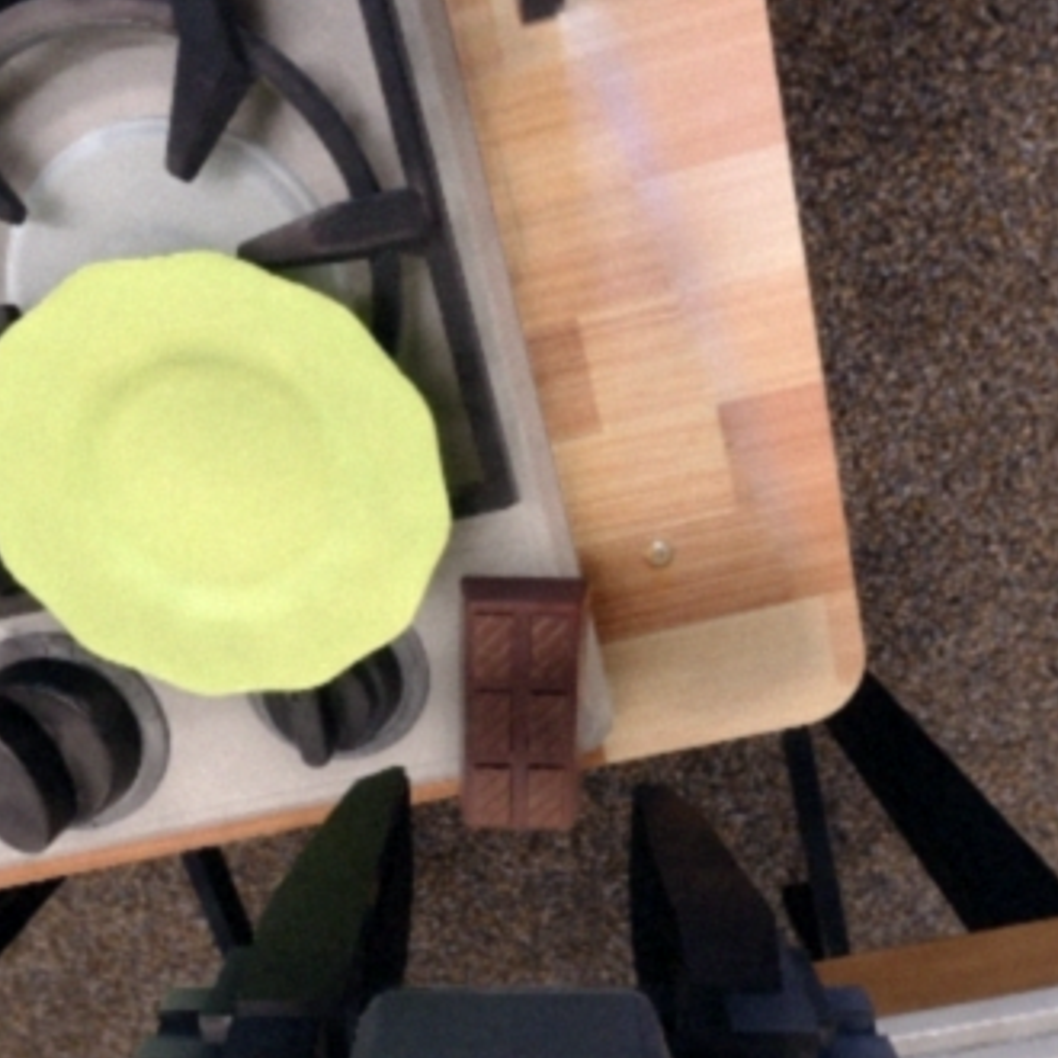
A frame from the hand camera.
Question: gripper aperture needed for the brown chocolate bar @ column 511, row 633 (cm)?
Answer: 3.2

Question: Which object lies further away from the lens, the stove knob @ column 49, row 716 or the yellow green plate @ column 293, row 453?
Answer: stove knob

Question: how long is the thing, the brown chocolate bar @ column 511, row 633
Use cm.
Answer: 6.7

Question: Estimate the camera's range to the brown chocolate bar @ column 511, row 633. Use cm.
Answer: 15.8

